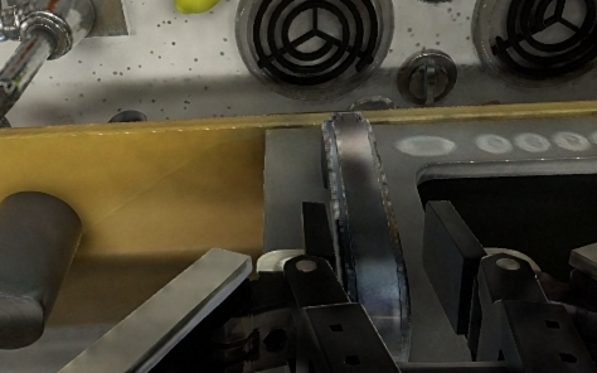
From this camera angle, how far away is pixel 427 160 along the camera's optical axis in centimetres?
23.8

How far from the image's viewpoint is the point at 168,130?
0.258 metres

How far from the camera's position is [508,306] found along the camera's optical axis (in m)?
0.103

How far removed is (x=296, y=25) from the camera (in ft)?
1.574

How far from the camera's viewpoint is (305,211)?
159mm

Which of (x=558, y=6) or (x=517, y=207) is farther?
(x=558, y=6)

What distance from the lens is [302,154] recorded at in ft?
0.800

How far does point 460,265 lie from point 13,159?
21.5cm

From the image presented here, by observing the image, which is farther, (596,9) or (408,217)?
(596,9)

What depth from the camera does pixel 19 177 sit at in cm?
27.1

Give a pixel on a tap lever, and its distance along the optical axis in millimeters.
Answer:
(3,25), 423 millimeters

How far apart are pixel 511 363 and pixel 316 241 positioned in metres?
0.058

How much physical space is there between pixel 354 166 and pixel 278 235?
4.2 cm

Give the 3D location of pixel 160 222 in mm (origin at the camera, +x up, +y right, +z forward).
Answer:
(-18, -70, 292)

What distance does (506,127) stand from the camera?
25.6 centimetres

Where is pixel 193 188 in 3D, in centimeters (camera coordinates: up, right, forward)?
(-0.1, -5.1, 27.9)

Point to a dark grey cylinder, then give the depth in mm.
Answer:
(27,260), 244 mm

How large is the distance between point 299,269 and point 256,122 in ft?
0.478
